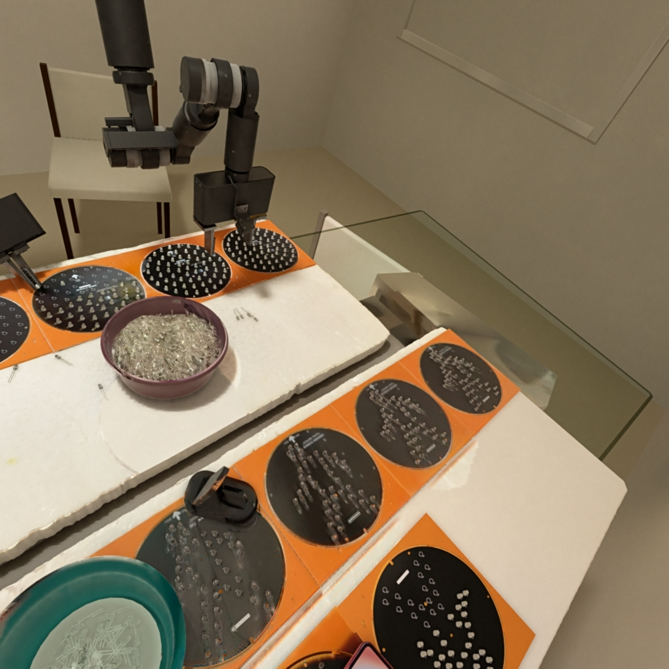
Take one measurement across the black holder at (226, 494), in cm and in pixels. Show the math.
Real size ≈ 10.2 cm
Opposite edges: (187, 484), (257, 503)
Apparent size = √((257 − 187)² + (503 − 484)²) = 73 px
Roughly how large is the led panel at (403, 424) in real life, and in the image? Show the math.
Real size ≈ 20.6 cm
Opposite edges: (364, 382), (443, 466)
Apparent size = √((443 − 364)² + (466 − 382)²) = 115 px
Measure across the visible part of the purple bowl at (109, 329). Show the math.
Real size ≈ 19.0 cm
Opposite edges: (123, 381), (207, 307)
Apparent size = √((207 − 123)² + (381 − 307)²) = 112 px
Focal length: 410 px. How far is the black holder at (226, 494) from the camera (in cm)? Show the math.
Depth = focal length × real size / apparent size = 410 × 10.2 / 73 = 57.3 cm
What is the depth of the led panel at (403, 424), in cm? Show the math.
Depth = focal length × real size / apparent size = 410 × 20.6 / 115 = 73.4 cm
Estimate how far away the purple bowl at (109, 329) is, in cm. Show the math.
Depth = focal length × real size / apparent size = 410 × 19.0 / 112 = 69.6 cm
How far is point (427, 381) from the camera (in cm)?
85.3
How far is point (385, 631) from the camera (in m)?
0.532
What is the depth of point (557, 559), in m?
0.666
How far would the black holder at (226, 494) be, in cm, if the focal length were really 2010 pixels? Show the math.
Depth = focal length × real size / apparent size = 2010 × 10.2 / 73 = 280.8 cm
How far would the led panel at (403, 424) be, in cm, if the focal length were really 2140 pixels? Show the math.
Depth = focal length × real size / apparent size = 2140 × 20.6 / 115 = 383.3 cm
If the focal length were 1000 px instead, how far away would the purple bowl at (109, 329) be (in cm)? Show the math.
Depth = focal length × real size / apparent size = 1000 × 19.0 / 112 = 169.6 cm
